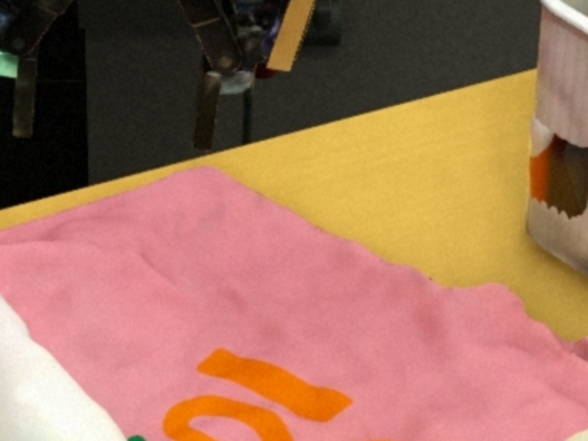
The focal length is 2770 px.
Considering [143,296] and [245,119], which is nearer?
[143,296]

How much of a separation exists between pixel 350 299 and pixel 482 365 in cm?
7.9

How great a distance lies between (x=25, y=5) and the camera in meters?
1.006

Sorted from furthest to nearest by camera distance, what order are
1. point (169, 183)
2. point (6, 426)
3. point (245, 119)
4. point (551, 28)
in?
1. point (245, 119)
2. point (169, 183)
3. point (551, 28)
4. point (6, 426)

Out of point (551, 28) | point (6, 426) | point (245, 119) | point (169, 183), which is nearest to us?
point (6, 426)

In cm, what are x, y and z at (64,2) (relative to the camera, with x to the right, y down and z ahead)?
(-8.3, -7.8, 99.9)

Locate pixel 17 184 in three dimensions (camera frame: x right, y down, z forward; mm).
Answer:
(-168, -22, 1688)

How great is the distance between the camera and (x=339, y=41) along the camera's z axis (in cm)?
261.0

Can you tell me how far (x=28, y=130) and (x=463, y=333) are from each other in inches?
13.59

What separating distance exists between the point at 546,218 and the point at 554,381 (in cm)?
10.1

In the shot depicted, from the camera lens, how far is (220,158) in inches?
56.27

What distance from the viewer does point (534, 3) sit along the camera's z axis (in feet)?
8.833

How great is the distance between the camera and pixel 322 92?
2.588 meters

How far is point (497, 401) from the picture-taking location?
1298 mm

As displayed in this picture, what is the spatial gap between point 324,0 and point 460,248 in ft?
4.008

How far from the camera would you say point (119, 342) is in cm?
132.8

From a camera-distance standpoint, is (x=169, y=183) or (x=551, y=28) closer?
(x=551, y=28)

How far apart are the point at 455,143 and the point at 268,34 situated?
0.439 m

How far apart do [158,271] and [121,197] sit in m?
0.064

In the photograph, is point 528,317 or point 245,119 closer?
point 528,317

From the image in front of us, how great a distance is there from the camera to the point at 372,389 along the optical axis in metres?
1.307

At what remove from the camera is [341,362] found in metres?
1.320

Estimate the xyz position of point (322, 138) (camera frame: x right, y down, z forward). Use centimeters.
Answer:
(1.5, -4.3, 144.3)
